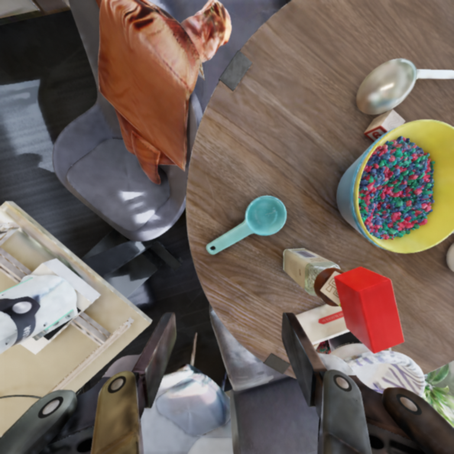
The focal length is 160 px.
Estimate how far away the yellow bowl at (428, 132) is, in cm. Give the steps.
True size: about 17.3 cm
Opposite edges: (403, 124), (403, 252)
Size in the image = 252 - 124 = 128 px
Distance = focal length * true size / size in the image = 160 * 17.3 / 128 = 21.6 cm
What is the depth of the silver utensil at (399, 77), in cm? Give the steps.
True size: about 5.3 cm
Opposite edges: (391, 59), (408, 94)
Size in the image = sqrt((408 - 391)^2 + (94 - 59)^2) = 39 px
Distance = focal length * true size / size in the image = 160 * 5.3 / 39 = 21.7 cm
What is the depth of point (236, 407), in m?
1.03
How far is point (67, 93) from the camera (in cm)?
110.7
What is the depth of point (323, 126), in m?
0.27
